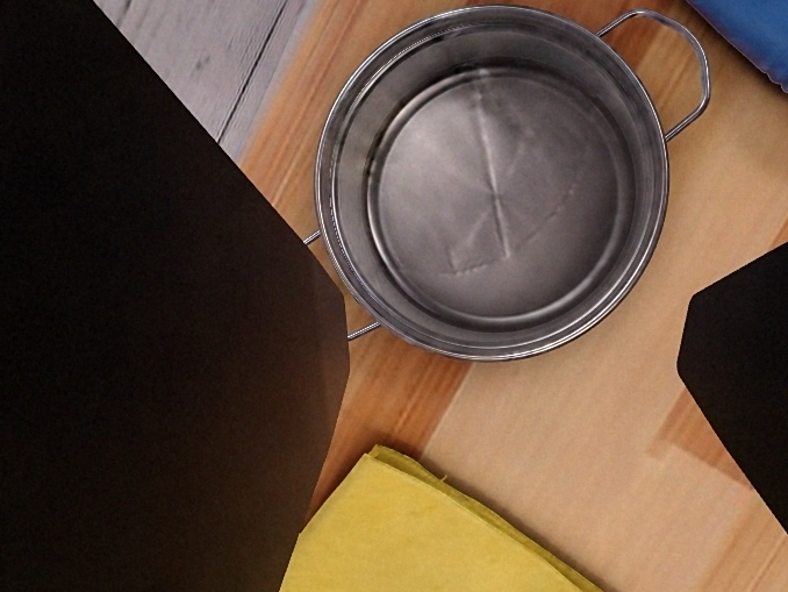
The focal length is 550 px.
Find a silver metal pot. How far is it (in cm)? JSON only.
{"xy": [456, 170], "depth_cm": 18.3}
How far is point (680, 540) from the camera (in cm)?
16.8
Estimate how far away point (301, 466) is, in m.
0.051
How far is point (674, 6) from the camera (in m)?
0.171
